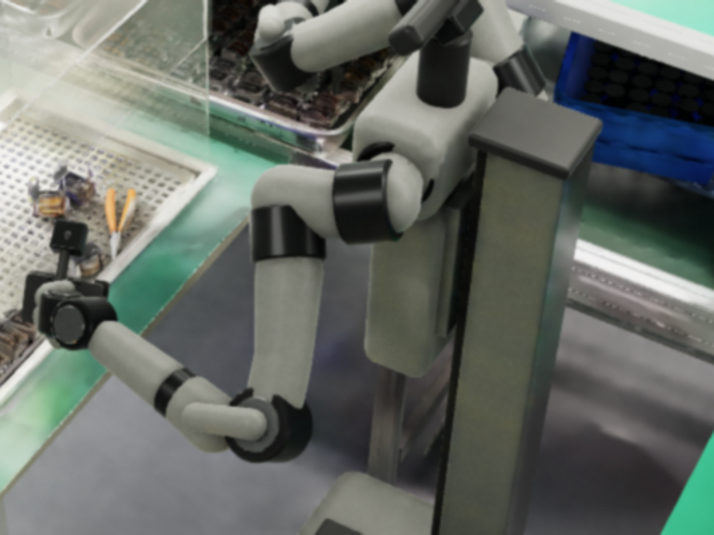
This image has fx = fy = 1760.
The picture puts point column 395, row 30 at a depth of 1.95 meters.
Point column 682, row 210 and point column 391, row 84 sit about 0.76 meters from each other.
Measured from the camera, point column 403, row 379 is 2.97 meters away.
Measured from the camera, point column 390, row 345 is 2.28 meters away.
